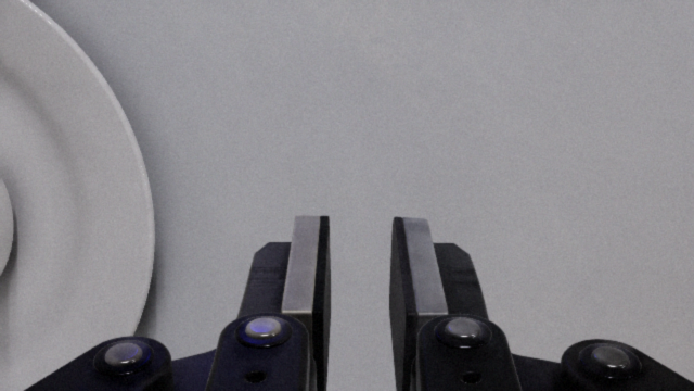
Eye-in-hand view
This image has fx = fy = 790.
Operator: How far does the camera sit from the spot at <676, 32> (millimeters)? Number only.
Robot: 277
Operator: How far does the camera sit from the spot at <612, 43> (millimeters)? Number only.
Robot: 278
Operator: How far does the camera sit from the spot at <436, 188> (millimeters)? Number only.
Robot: 290
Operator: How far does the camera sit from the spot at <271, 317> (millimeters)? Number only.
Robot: 109
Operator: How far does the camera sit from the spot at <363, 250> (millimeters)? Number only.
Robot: 296
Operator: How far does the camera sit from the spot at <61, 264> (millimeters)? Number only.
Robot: 294
